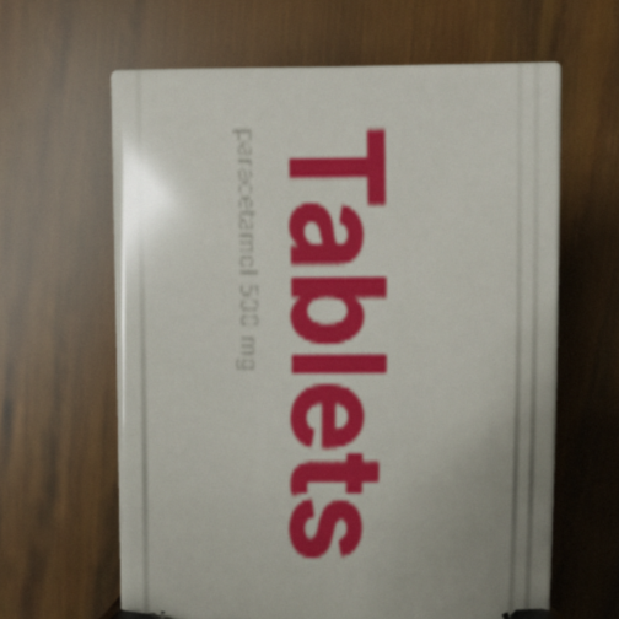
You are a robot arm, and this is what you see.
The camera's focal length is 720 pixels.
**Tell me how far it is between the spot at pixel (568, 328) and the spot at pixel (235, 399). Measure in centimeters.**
approximately 8.1 centimeters

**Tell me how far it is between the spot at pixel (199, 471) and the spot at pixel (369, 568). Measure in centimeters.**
approximately 2.2 centimeters

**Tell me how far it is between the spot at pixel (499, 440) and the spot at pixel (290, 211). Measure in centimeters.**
approximately 3.4 centimeters

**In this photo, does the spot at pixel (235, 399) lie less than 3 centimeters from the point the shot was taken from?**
no

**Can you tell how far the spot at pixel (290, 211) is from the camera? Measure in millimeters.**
approximately 79 millimeters

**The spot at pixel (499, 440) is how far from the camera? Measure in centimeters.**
approximately 7.8 centimeters

